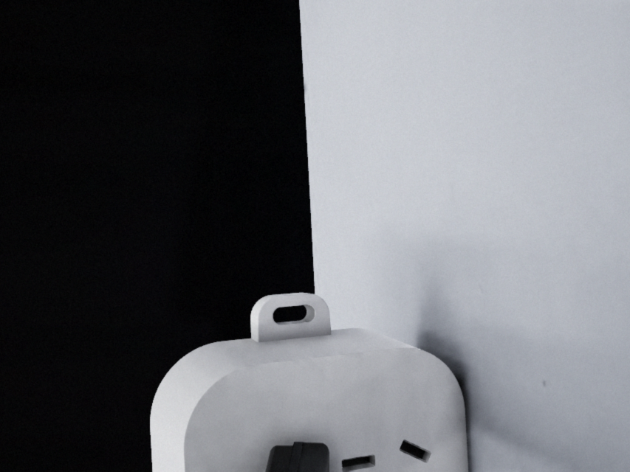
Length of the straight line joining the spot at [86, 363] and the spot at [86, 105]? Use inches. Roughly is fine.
15 inches.
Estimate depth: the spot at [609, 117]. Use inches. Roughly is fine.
5 inches.
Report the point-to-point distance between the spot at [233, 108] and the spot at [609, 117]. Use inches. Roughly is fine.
46 inches.
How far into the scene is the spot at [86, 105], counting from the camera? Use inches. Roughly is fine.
47 inches.
